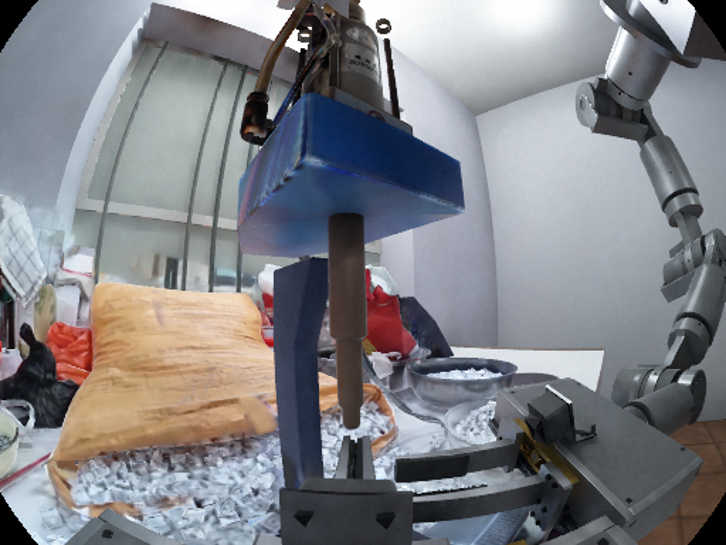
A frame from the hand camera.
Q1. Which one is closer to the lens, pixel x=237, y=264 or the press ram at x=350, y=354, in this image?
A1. The press ram at x=350, y=354, I think.

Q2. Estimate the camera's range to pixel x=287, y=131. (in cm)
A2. 11 centimeters or so.

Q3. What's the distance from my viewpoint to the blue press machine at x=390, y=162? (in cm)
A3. Estimated at 12 centimeters.

